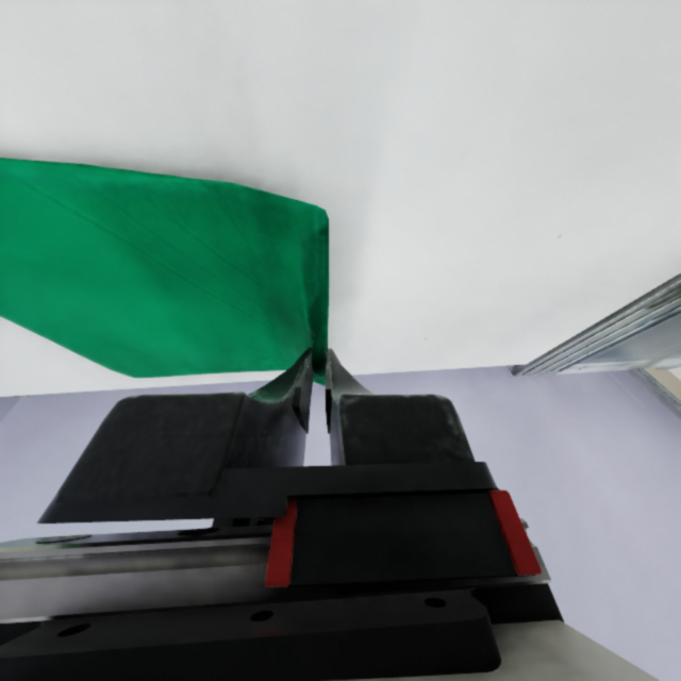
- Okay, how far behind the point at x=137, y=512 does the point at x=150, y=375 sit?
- 0.183 m
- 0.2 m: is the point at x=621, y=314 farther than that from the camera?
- yes
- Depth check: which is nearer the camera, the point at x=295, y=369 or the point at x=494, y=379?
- the point at x=295, y=369
